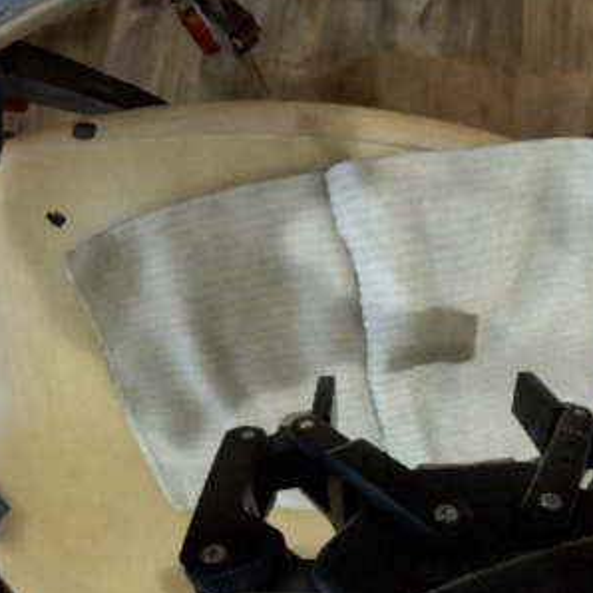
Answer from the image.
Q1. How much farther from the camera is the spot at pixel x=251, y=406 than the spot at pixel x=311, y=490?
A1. about 4.4 inches

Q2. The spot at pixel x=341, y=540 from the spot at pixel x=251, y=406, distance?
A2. about 6.3 inches

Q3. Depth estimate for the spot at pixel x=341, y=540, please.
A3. about 2.7 inches

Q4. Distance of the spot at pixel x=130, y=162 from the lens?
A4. about 8.2 inches

